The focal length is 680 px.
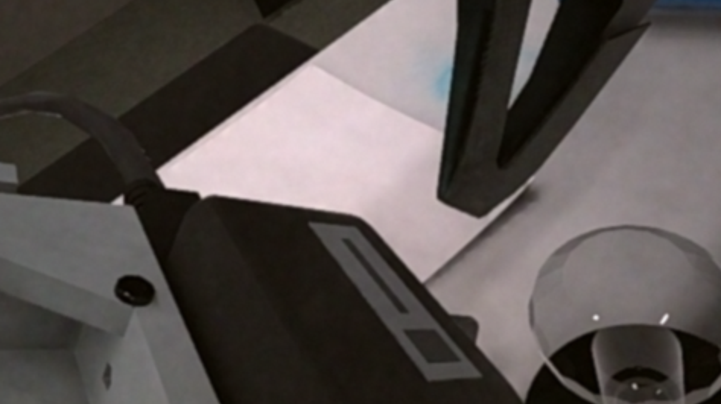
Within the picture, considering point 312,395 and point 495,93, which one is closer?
point 312,395

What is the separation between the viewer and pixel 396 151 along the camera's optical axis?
0.273 meters

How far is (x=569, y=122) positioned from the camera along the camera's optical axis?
0.147 metres

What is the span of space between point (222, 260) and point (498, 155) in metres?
0.085

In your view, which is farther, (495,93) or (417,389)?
(495,93)

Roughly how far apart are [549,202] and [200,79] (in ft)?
1.951

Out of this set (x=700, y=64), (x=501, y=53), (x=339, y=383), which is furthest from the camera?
(x=700, y=64)

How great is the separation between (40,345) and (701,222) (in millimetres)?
190

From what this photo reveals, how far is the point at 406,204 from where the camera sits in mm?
251

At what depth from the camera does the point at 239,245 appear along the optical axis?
70 millimetres

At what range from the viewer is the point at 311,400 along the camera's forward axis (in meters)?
0.057

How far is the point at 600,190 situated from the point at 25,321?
0.193 m

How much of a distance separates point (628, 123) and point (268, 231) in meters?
0.204

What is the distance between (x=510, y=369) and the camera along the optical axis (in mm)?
196

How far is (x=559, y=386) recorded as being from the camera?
0.163 meters

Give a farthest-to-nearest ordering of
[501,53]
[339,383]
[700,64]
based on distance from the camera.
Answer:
[700,64], [501,53], [339,383]

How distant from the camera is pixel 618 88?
0.259 metres

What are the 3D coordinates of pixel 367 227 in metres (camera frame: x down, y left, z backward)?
(0.003, -0.001, -0.086)

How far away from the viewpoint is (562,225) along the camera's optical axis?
0.225 m

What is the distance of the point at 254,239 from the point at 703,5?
0.242 m

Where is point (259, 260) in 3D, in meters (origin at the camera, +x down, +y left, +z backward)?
(0.006, 0.010, -0.068)

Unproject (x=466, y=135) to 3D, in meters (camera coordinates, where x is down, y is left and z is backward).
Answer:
(-0.013, -0.020, -0.132)
